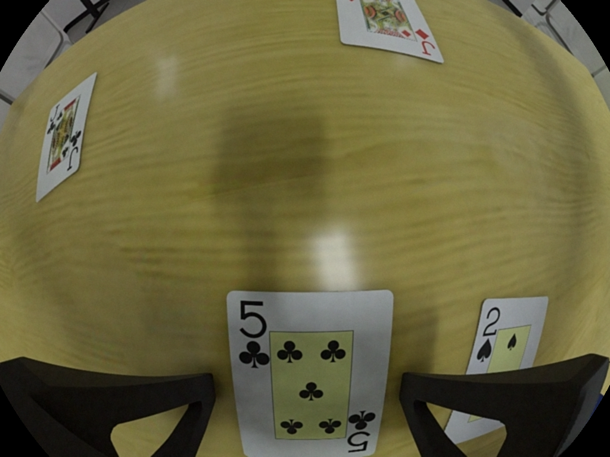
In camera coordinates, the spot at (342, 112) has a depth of 0.094 meters.
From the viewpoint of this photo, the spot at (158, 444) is 0.074 meters away.
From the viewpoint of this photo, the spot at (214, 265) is 0.086 meters away.
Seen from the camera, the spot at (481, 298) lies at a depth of 0.084 meters.
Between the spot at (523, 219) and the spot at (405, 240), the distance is 0.079 meters.
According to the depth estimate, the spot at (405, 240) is 0.088 meters from the camera.
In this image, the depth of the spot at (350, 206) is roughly 0.089 meters.
